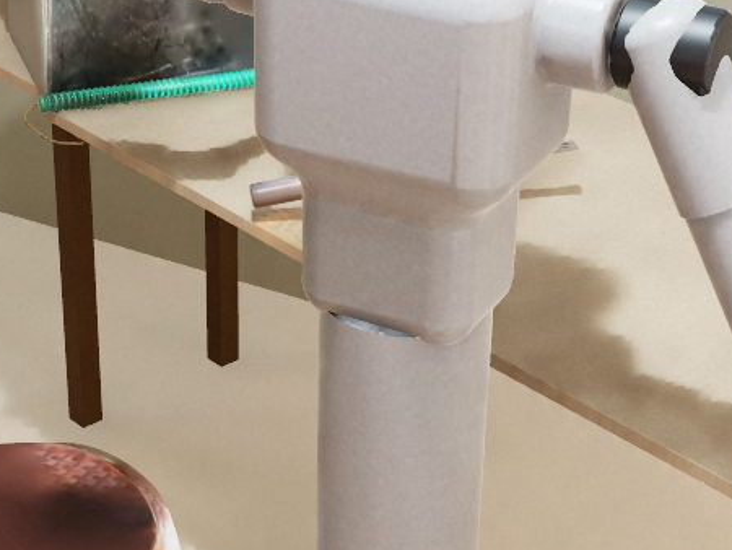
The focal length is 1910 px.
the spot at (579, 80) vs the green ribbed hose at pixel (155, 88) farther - The green ribbed hose at pixel (155, 88).
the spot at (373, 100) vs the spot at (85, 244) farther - The spot at (85, 244).
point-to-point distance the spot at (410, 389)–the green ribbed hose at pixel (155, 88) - 0.87 m.
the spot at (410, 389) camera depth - 1.81 m.
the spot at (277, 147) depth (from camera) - 1.73 m.
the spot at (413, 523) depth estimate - 1.88 m.
